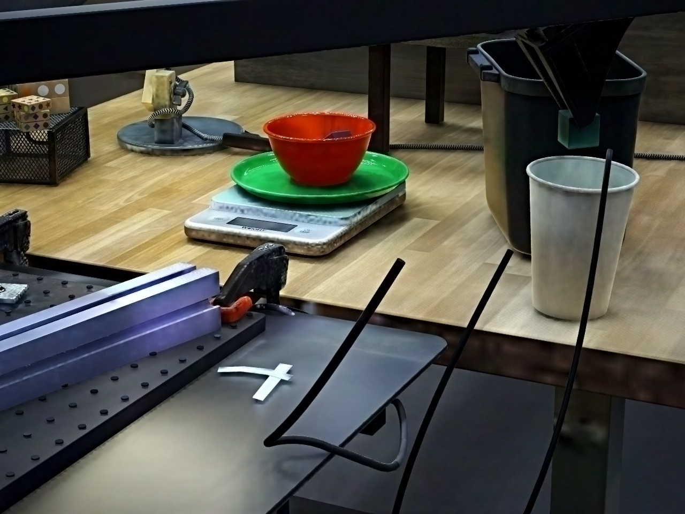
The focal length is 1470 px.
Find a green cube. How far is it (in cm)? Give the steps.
Position in the image: (570, 128)
Endpoints: (558, 129), (599, 130)
Size in the image = √((599 − 558)² + (130 − 129)²) = 41 px
True size ≈ 3.4 cm
Depth = focal length × true size ÷ size in the image = 1470 × 3.4 ÷ 41 = 121.9 cm
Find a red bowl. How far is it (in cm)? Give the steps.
Position in the image: (306, 135)
Endpoints: (271, 149), (366, 149)
Size in the image = 366 − 271 = 95 px
True size ≈ 9.2 cm
Depth = focal length × true size ÷ size in the image = 1470 × 9.2 ÷ 95 = 142.4 cm
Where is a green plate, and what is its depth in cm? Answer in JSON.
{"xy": [251, 176], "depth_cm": 146.5}
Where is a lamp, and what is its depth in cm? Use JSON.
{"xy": [173, 136], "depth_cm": 165.7}
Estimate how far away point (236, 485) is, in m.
0.914
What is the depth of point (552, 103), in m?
1.248
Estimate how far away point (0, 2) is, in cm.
95.2
